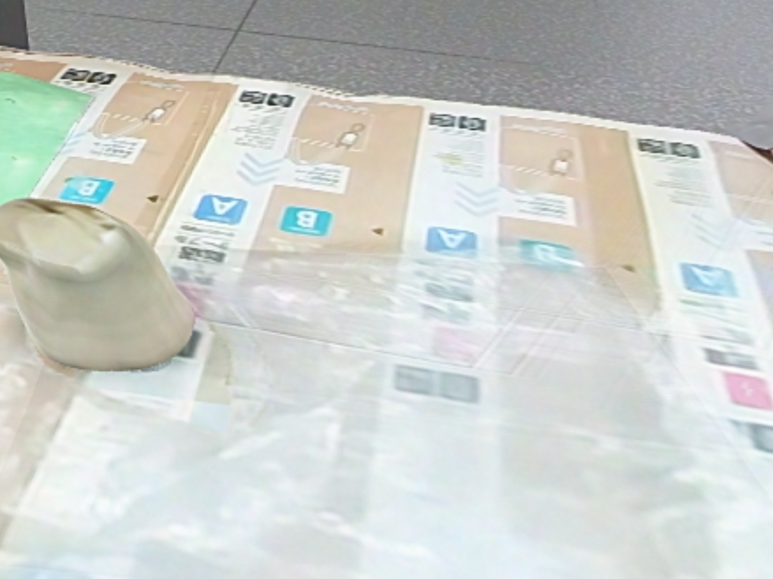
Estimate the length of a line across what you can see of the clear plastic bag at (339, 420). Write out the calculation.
Real span ≈ 22.2 cm
Opposite edges: (33, 390), (743, 460)
Span in the image = √((743 - 33)² + (460 - 390)²) = 713 px
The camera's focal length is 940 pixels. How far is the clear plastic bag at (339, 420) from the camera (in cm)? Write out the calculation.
Depth = focal length · real span / span in the image = 940 · 22.2 / 713 = 29.3 cm
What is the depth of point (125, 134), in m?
0.447
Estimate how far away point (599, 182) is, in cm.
42.5
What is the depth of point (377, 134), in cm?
45.5
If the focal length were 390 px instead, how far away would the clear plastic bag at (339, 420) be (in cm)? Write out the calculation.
Depth = focal length · real span / span in the image = 390 · 22.2 / 713 = 12.1 cm
